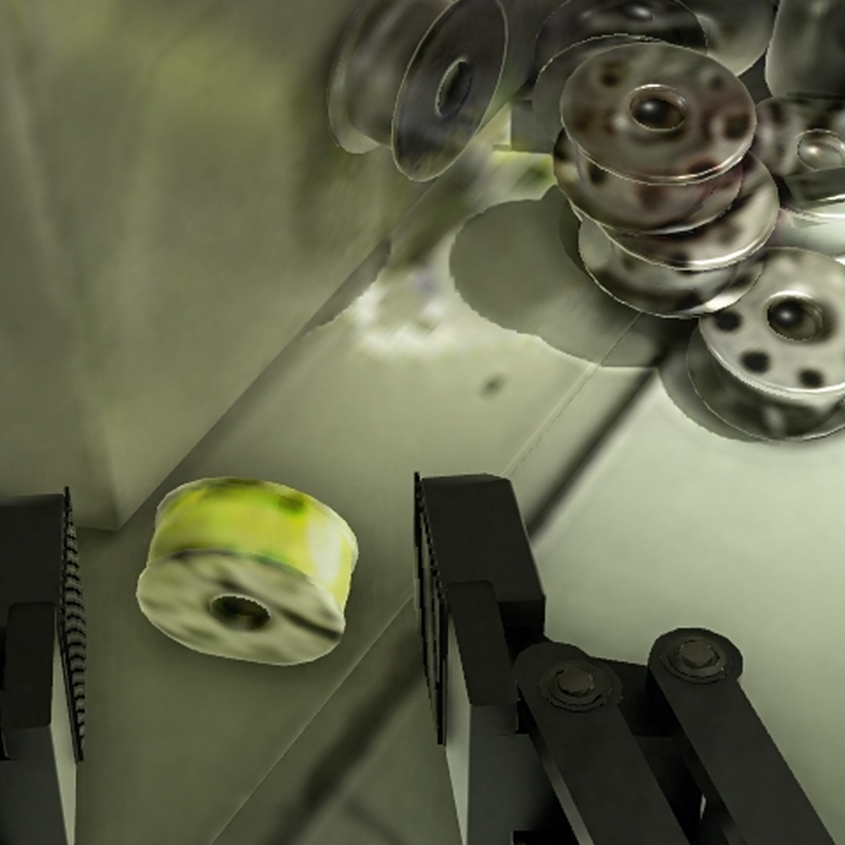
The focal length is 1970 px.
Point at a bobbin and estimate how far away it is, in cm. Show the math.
Pixel: (269, 567)
Opposite edges: (150, 551), (348, 588)
Size in the image = sqrt((348 - 150)^2 + (588 - 551)^2) = 201 px
Actual size ≈ 1.9 cm
Distance = focal length * actual size / size in the image = 1970 * 1.9 / 201 = 18.6 cm
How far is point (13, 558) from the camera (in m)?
0.169
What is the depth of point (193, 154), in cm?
18.6
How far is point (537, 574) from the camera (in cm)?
16.6
